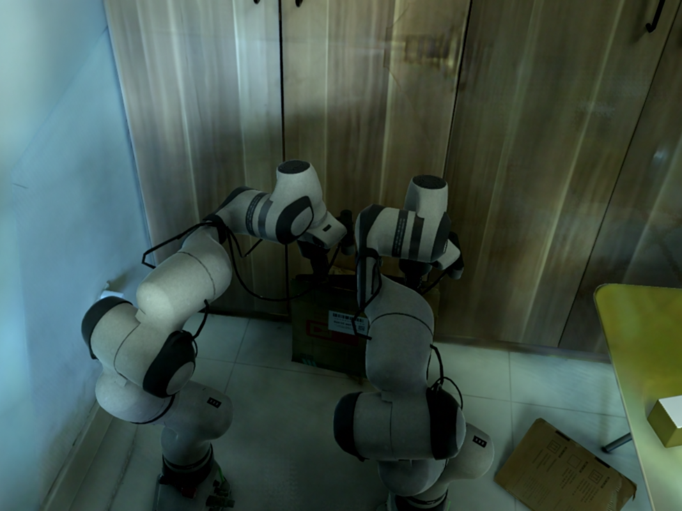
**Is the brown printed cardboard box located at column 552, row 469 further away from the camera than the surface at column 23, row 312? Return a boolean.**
true

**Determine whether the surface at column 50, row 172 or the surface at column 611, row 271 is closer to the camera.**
the surface at column 50, row 172

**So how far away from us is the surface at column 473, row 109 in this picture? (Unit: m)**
~1.60 m

